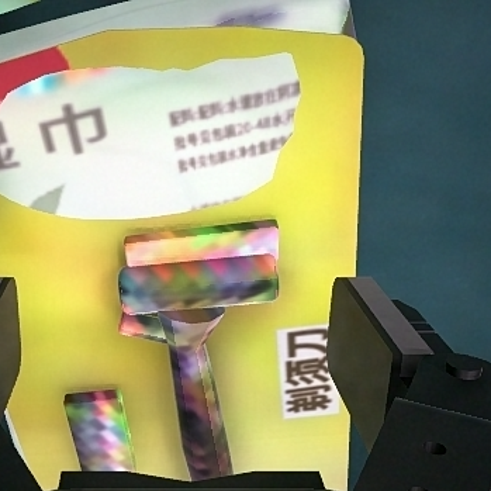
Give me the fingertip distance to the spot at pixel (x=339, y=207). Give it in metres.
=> 0.046 m.
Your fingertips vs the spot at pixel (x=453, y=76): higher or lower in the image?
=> The fingertips are lower in the image.
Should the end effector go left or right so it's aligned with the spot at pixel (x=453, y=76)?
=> Going by the photo, right.
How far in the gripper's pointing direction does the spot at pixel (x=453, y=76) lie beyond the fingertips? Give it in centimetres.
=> 5.6 cm.
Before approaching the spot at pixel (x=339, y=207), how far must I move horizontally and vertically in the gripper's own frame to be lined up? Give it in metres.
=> It's 0.038 m right and 0.020 m up.
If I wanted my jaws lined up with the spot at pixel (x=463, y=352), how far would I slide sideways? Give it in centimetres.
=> 9.9 cm right, roughly.
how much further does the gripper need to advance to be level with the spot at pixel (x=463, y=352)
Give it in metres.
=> About 0.075 m along the axis.
